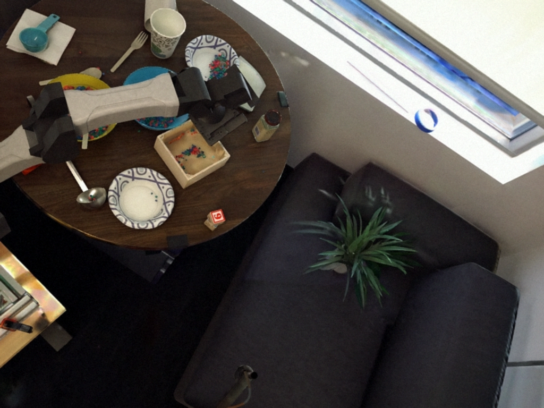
What's the z-distance of the potted plant at <359, 257> from the camera? Round it.
Roughly 1.9 metres from the viewpoint.

Is the spot at pixel <126, 301> less than 3 metres out from the lens? True or false?
True.

I want to know how far the blue tape roll at <428, 130> is from the camera. Round it.
Approximately 1.8 metres.

Distance of the cream fork at <136, 45> from the lens? Round it.
The depth is 1.3 metres.

Find the distance between the spot at pixel <290, 207> and the camera. Round it.
Roughly 2.1 metres from the viewpoint.

Find the distance between the paper bowl at <136, 188> and the camera. Round it.
I'd say 1.2 metres.

If I'm looking through this camera, how far away is the wooden box at <187, 140>? Round it.
1.3 metres or so.

Is the distance from the camera to the spot at pixel <323, 165> greater than the distance to the spot at pixel <169, 173>? True or false?
True.

